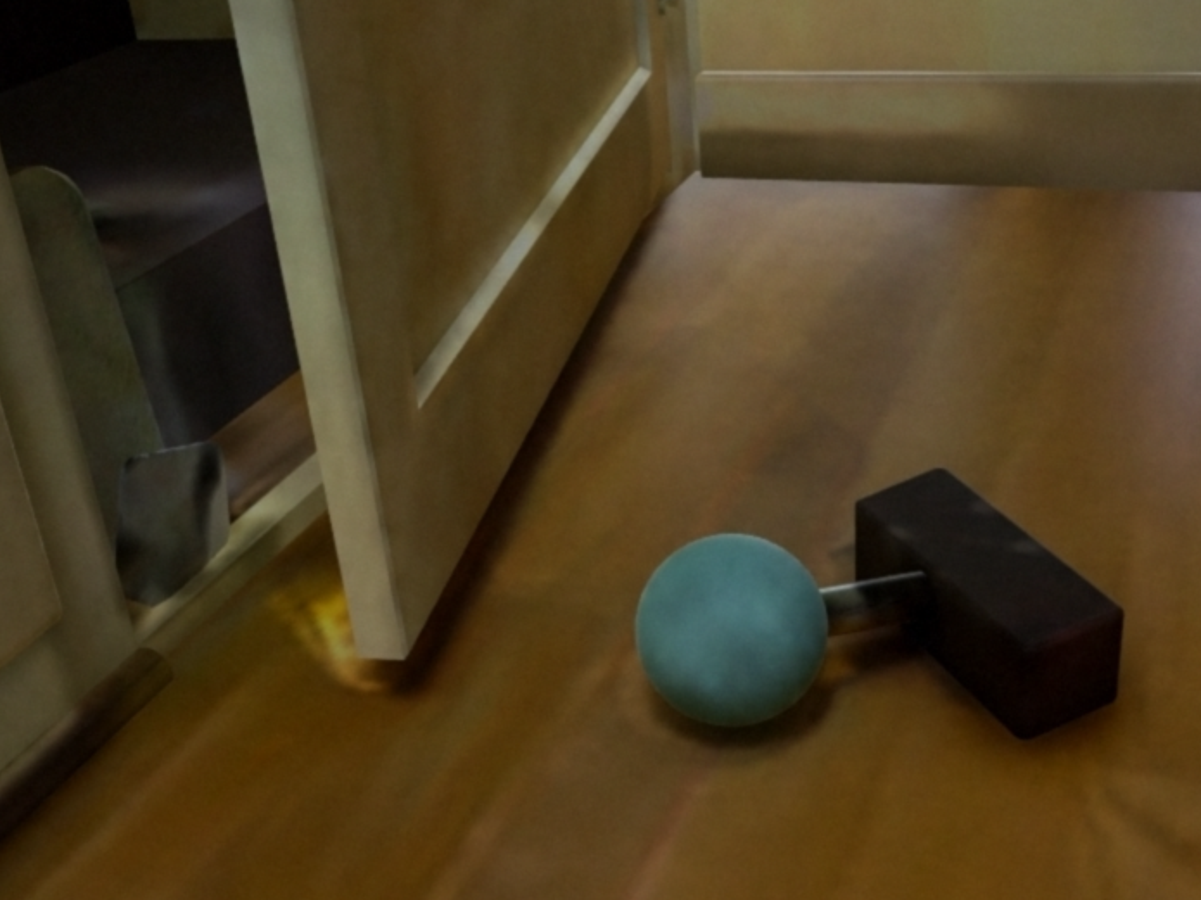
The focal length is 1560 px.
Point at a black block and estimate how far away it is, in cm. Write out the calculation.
Pixel: (997, 612)
Edges: (644, 588), (1123, 608)
Apparent size = √((1123 − 644)² + (608 − 588)²) = 479 px
True size ≈ 14.7 cm
Depth = focal length × true size / apparent size = 1560 × 14.7 / 479 = 47.9 cm
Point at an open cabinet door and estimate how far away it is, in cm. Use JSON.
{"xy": [410, 145], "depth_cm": 53.8}
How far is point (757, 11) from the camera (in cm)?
97.3
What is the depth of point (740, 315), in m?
0.811
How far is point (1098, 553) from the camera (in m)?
0.574
